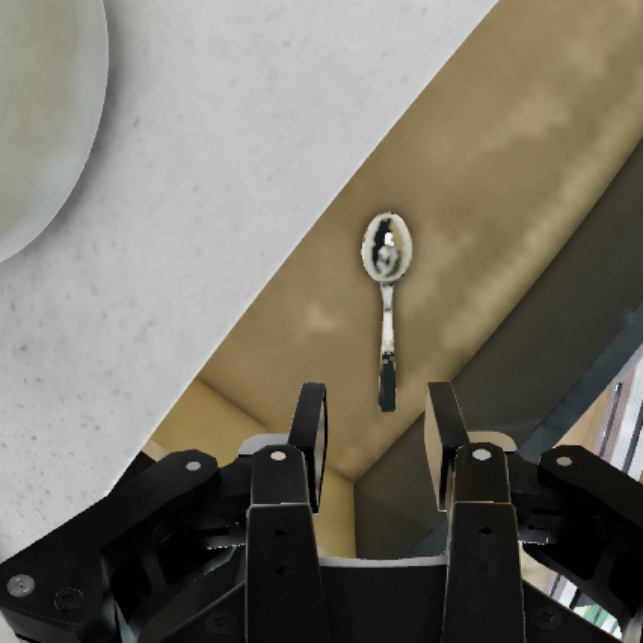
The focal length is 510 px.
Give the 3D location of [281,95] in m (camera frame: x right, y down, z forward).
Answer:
(-0.016, -0.082, 0.174)

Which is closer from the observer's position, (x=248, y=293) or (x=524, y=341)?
(x=248, y=293)

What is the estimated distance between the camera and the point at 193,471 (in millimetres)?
108

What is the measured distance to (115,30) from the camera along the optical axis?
0.168 metres

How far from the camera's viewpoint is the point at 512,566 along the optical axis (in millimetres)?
72

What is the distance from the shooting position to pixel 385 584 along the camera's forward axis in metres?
0.079

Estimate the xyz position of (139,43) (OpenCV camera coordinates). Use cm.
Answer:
(-7.4, -10.4, 17.0)

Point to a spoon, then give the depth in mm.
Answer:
[385,240], 353 mm

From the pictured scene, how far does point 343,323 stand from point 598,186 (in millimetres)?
220

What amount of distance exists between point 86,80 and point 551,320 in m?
0.292

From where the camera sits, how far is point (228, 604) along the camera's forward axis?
0.246 feet

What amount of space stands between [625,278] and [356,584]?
255 millimetres

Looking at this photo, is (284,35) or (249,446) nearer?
(249,446)

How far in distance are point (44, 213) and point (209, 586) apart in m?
0.592

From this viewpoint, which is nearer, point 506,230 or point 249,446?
point 249,446

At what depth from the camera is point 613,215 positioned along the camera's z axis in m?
0.308

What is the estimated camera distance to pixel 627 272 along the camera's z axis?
26.0 centimetres

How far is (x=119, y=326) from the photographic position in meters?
0.204
